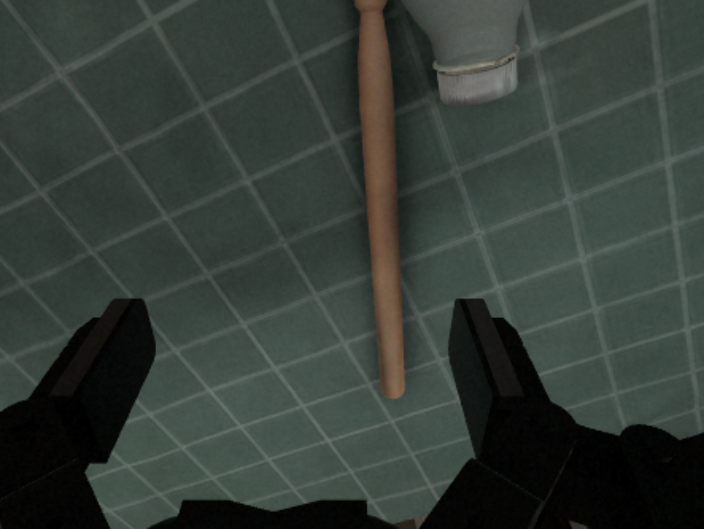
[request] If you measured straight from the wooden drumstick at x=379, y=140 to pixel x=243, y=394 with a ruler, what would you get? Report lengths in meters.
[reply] Looks like 0.20 m.
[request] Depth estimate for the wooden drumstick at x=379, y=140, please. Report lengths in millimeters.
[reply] Its depth is about 218 mm.
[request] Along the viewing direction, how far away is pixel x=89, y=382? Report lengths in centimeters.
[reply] Close to 10 cm.
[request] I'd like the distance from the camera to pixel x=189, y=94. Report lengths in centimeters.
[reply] 22 cm from the camera.
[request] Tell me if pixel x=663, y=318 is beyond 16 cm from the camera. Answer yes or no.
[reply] yes
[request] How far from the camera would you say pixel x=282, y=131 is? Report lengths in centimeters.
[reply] I'd estimate 23 cm.
